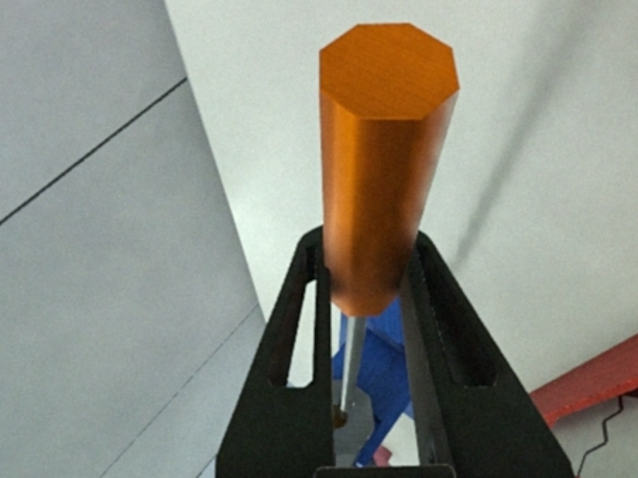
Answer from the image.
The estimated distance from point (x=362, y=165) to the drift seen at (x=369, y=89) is 1 cm.
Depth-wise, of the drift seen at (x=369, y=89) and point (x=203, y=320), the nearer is the drift seen at (x=369, y=89).
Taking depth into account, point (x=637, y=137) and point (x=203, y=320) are 49 cm apart.
